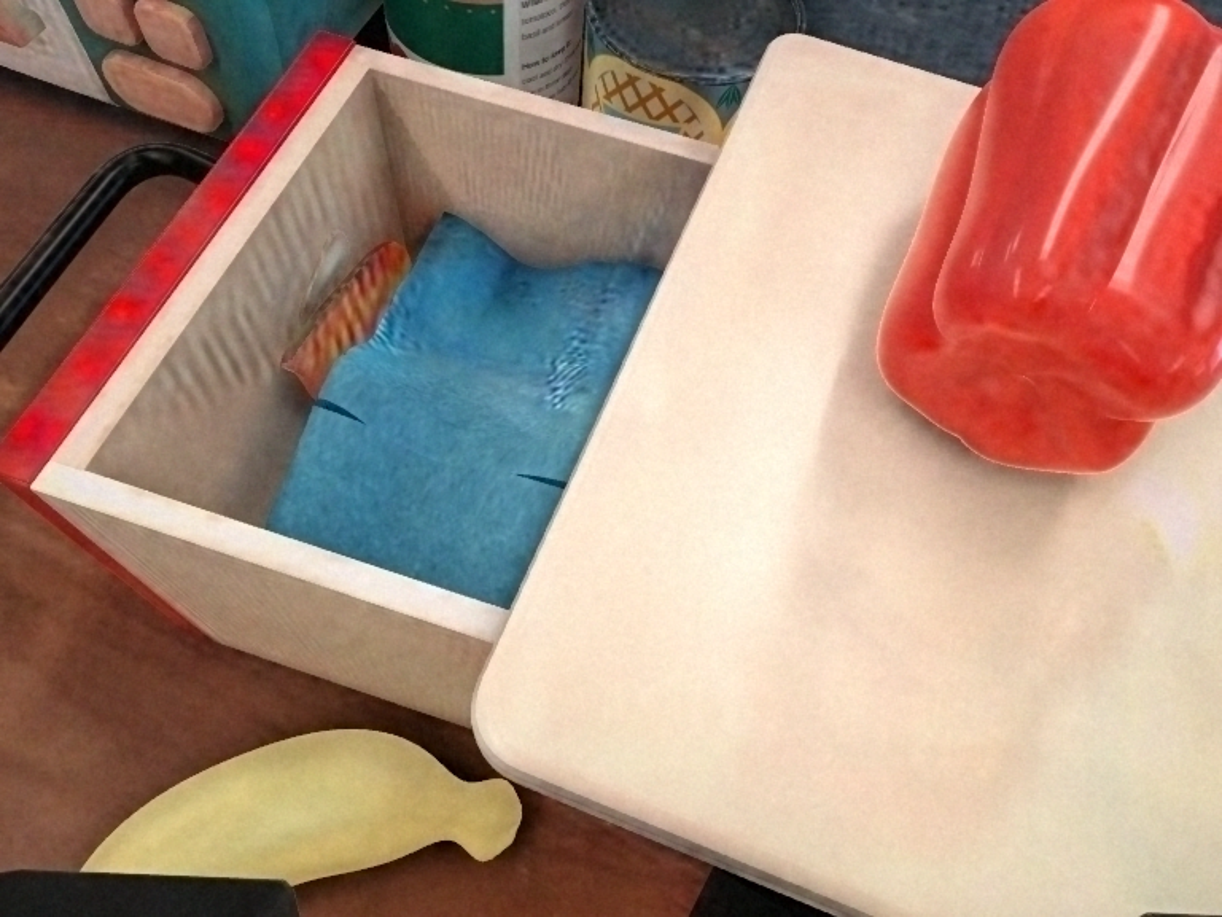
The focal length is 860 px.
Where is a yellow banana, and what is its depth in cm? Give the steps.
Pixel: (333, 799)
Edge pixels: (288, 738), (307, 880)
Span in the image = sqrt((307 - 288)^2 + (880 - 738)^2) = 143 px
Physical span ≈ 2.8 cm
Depth = focal length * physical span / span in the image = 860 * 2.8 / 143 = 16.8 cm
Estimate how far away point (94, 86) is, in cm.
27.5
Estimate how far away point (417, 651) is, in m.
0.148
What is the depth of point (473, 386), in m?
0.201
